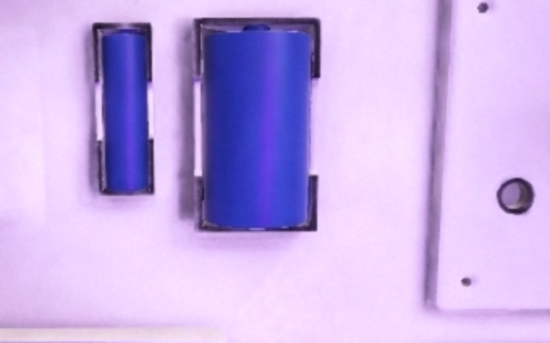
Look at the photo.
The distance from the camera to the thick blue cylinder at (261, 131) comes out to 0.200 metres.
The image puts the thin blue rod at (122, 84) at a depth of 0.213 metres.
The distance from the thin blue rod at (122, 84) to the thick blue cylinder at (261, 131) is 0.048 metres.
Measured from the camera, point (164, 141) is 0.230 metres away.
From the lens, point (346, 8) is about 0.232 metres away.
